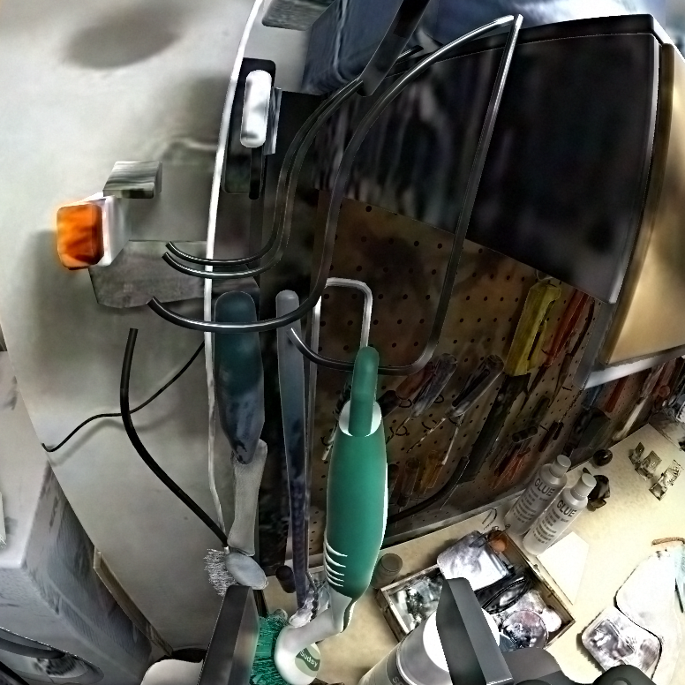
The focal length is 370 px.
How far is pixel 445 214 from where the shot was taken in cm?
10.6

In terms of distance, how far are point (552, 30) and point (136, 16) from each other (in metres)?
0.289

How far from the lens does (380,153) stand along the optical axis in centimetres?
13.9

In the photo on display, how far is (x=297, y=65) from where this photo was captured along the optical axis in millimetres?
236

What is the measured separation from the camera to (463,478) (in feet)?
1.476

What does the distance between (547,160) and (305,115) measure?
0.597 feet

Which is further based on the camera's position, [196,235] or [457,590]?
[196,235]

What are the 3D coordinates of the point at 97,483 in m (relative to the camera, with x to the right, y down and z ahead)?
(-0.283, 0.165, 0.344)

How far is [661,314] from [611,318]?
0.025 metres

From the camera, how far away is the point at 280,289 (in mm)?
253

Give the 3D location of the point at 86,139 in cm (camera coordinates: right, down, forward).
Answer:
(-19.2, -15.3, 20.4)

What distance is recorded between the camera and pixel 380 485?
101 millimetres

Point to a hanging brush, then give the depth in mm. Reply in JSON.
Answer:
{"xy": [242, 420], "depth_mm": 154}

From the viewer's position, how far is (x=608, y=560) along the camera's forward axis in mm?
492

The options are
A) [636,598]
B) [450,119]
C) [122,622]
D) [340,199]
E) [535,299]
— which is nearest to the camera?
[340,199]

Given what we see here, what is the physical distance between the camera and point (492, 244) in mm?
90

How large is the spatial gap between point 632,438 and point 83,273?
1.247m

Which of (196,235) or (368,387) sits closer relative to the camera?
(368,387)

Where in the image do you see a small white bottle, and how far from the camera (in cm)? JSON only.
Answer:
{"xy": [568, 509], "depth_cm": 45.9}
